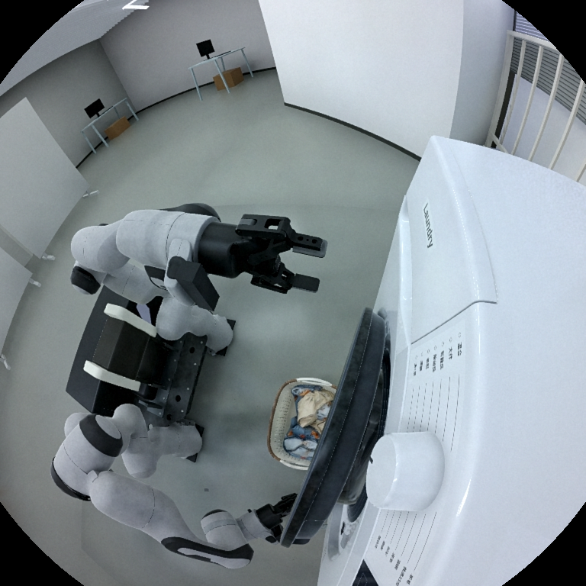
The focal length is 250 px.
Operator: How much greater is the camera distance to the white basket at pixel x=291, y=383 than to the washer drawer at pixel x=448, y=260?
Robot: The white basket at pixel x=291, y=383 sits 64.4cm further back.
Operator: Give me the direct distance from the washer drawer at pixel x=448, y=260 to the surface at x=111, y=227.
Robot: ~59.2cm
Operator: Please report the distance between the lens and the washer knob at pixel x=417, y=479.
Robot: About 9.1cm.
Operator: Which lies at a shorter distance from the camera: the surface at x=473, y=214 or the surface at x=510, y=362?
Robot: It looks like the surface at x=510, y=362 is nearer.
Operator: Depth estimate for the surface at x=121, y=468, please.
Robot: The surface at x=121, y=468 sits about 82.2cm away.
